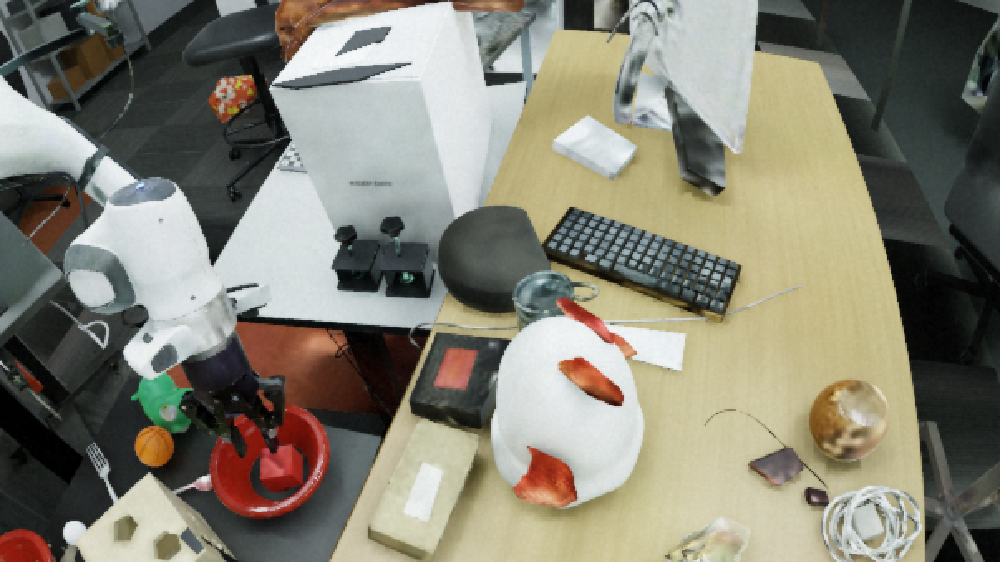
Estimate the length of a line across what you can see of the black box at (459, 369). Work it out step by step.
True size ≈ 12.4 cm
Endpoints: (446, 422), (469, 335)
Apparent size = √((469 - 446)² + (422 - 335)²) = 90 px
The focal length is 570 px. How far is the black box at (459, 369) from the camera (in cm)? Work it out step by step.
Depth = focal length · true size / apparent size = 570 · 12.4 / 90 = 78.5 cm
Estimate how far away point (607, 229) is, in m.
0.932
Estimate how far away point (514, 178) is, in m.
1.090
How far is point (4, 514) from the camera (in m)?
1.558
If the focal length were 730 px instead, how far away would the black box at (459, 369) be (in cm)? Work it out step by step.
Depth = focal length · true size / apparent size = 730 · 12.4 / 90 = 100.6 cm
